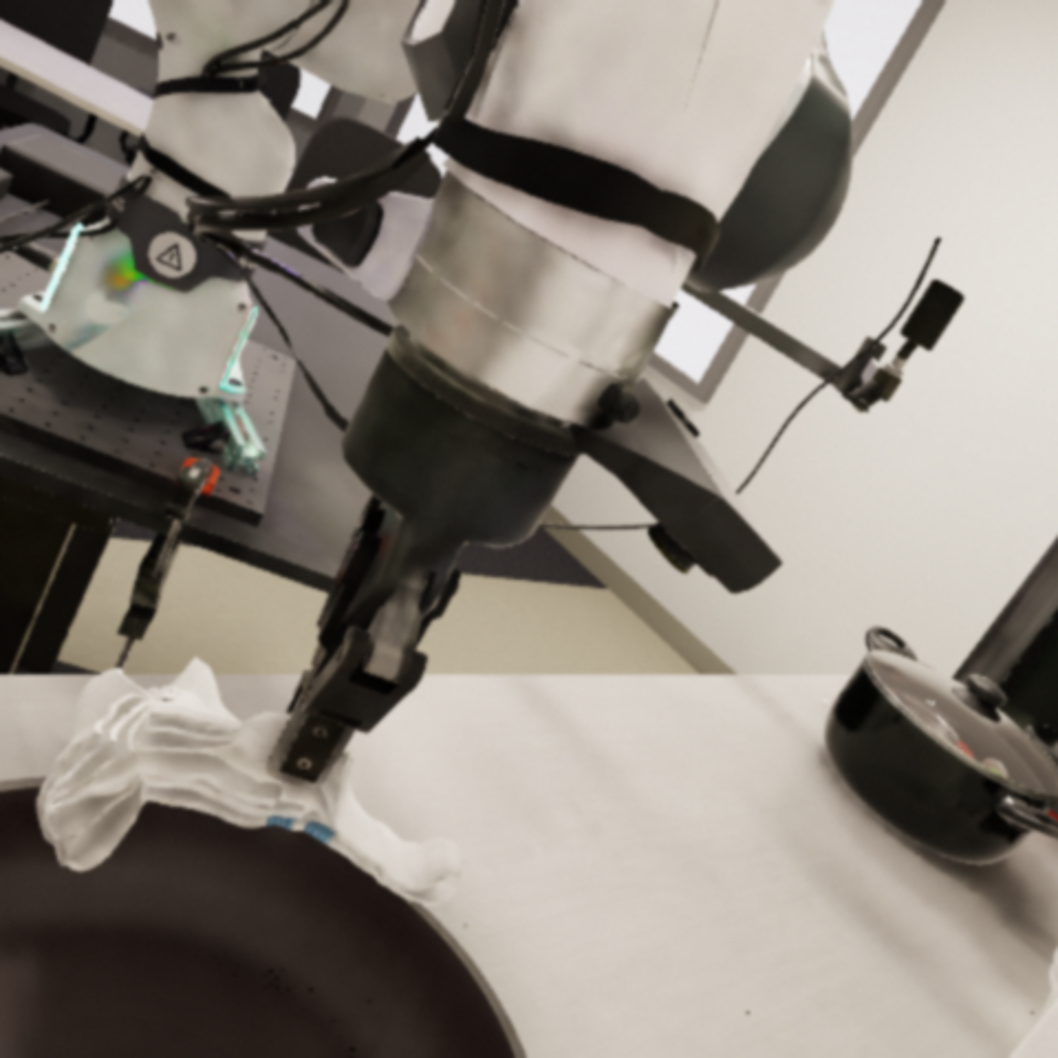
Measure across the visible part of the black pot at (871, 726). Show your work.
True size ~ 22.9 cm
Opposite edges: (831, 708), (1017, 847)
Size in the image = sqrt((1017 - 831)**2 + (847 - 708)**2) = 232 px
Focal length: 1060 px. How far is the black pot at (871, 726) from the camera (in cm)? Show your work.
Distance from the camera = focal length * true size / size in the image = 1060 * 22.9 / 232 = 104.6 cm
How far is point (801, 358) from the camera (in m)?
1.092
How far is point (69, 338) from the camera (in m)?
0.846
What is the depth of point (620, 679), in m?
1.049
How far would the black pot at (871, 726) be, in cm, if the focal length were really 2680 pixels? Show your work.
Distance from the camera = focal length * true size / size in the image = 2680 * 22.9 / 232 = 264.5 cm
